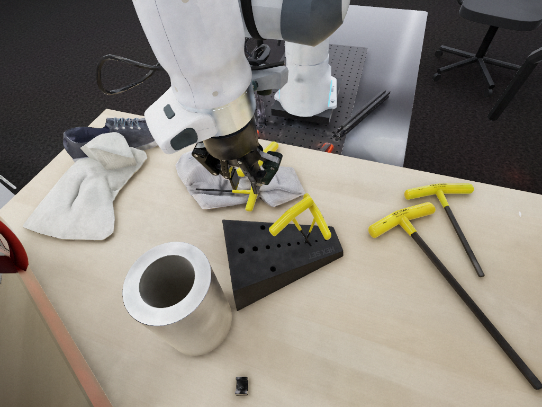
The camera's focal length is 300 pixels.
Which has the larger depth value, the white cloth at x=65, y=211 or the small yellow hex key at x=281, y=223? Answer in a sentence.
For the white cloth at x=65, y=211 versus the small yellow hex key at x=281, y=223, the deeper object is the white cloth.
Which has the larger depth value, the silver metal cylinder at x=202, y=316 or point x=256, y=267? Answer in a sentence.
For the silver metal cylinder at x=202, y=316 versus point x=256, y=267, the deeper object is point x=256, y=267.
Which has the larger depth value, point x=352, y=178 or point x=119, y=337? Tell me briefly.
For point x=352, y=178 versus point x=119, y=337, the deeper object is point x=352, y=178.
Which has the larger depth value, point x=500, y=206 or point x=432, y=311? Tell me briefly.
For point x=500, y=206 versus point x=432, y=311, the deeper object is point x=500, y=206.
